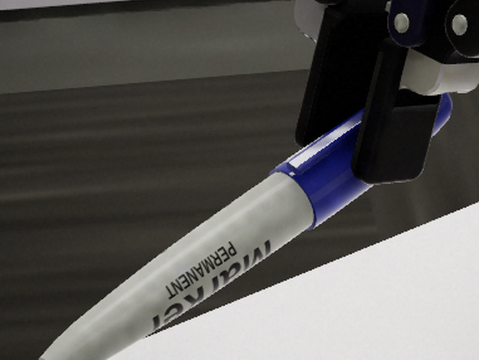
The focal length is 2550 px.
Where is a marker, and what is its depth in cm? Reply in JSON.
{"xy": [229, 237], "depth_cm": 62.7}
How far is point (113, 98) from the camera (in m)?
2.186
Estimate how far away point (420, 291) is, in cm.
83.7
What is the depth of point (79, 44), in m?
2.265
